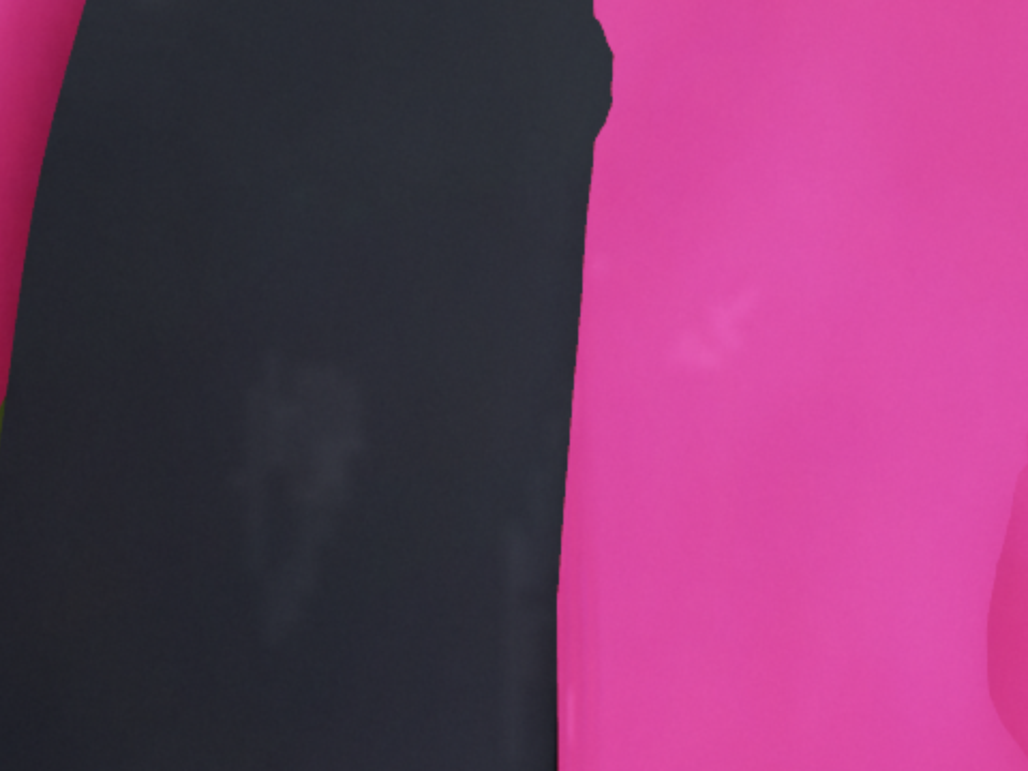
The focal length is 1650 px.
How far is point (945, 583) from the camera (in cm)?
16.6
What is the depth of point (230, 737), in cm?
17.6
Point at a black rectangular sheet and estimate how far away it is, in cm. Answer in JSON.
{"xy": [322, 144], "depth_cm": 18.9}
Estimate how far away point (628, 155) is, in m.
0.184
